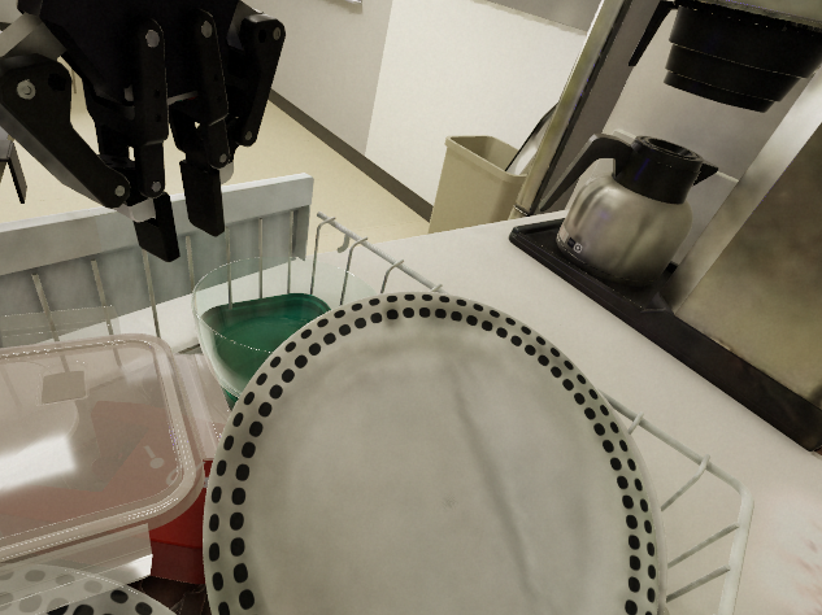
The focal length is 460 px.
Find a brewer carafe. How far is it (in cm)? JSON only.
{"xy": [634, 197], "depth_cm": 60.9}
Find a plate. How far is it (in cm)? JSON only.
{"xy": [659, 519], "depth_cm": 28.9}
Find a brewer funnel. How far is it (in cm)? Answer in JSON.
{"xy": [725, 51], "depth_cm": 48.1}
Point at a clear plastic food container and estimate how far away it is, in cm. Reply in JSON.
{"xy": [48, 524], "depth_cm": 20.7}
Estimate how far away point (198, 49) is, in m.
0.183
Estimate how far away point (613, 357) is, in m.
0.540
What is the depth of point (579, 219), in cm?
66.0
